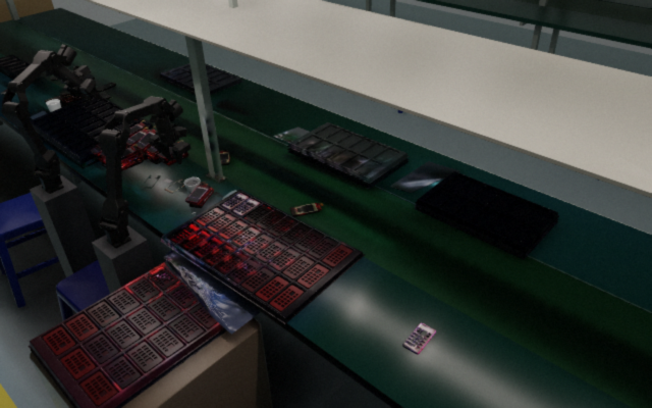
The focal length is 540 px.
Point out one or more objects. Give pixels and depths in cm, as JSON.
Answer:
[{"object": "black trays", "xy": [361, 164], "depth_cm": 221.9}, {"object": "green conveyor belt", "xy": [390, 228], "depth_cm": 195.0}, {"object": "white post", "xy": [207, 108], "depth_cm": 205.4}]

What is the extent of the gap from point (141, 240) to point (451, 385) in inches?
46.20

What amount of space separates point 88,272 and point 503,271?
1.677m

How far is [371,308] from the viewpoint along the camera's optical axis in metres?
1.637

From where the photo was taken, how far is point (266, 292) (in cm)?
169.0

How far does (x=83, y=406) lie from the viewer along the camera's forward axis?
1.452 m

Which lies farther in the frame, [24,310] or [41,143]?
[24,310]

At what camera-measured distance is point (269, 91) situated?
9.656 ft

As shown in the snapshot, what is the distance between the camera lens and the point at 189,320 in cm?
169.1

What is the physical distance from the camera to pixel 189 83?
9.954 ft

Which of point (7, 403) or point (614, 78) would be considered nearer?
point (614, 78)

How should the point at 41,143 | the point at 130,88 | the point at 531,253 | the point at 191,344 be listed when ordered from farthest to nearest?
the point at 130,88
the point at 41,143
the point at 531,253
the point at 191,344

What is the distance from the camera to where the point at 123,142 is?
1797 mm

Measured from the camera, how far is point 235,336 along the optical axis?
1686 mm

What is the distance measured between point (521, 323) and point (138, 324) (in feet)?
3.811

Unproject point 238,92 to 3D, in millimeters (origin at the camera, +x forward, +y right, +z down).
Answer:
(2943, -475, -609)

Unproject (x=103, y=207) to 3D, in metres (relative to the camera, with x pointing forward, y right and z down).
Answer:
(1.865, -0.770, 0.012)

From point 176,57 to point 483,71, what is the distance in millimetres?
2448
